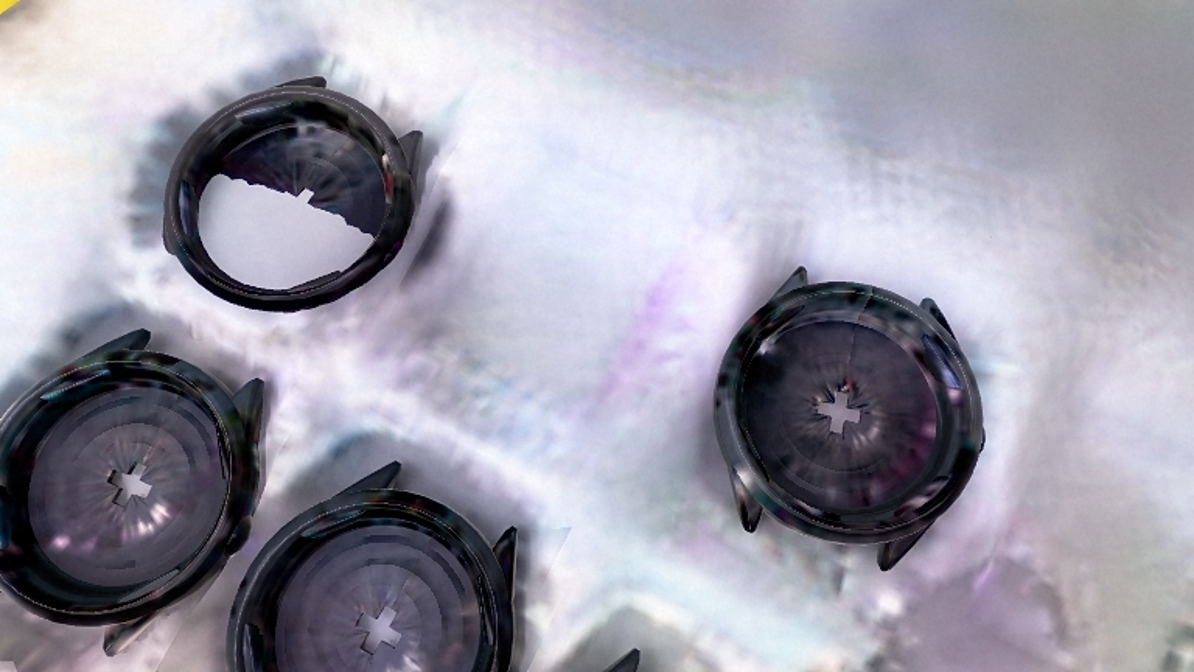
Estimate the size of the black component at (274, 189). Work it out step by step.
Real size ≈ 4.6 cm
Opposite edges: (186, 140), (395, 256)
Size in the image = √((395 − 186)² + (256 − 140)²) = 239 px
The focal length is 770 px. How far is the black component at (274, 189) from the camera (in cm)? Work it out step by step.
Distance from the camera = focal length × real size / size in the image = 770 × 4.6 / 239 = 14.8 cm
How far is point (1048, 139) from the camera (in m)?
0.150
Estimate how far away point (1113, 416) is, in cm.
14.1
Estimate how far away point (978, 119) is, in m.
0.151
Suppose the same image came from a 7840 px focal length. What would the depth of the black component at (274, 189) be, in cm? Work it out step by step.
Distance from the camera = focal length × real size / size in the image = 7840 × 4.6 / 239 = 150.9 cm
